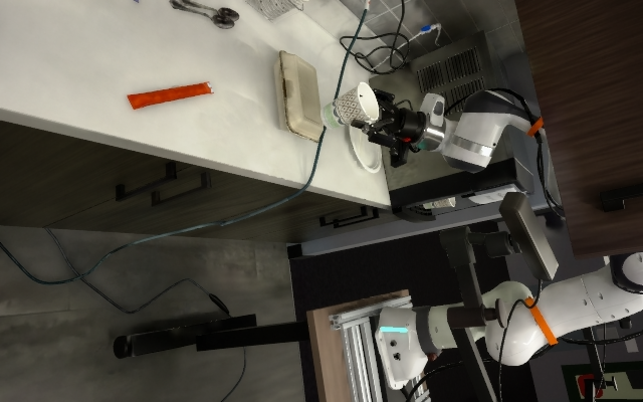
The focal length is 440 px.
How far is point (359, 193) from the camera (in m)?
1.43
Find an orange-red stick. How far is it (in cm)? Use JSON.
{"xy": [133, 98], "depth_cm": 77.7}
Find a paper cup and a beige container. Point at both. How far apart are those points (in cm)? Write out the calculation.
Paper cup: at (352, 104), depth ≈ 96.0 cm
Beige container: at (291, 108), depth ≈ 110.9 cm
Offset across the image ≈ 14.4 cm
Depth offset = 110.9 - 96.0 = 14.9 cm
Straight-line distance = √(offset across the image² + depth offset²) = √(14.4² + 14.9²) = 20.7 cm
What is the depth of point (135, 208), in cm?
126.3
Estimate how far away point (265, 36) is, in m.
1.19
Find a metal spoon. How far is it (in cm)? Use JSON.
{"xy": [222, 22], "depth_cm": 103.8}
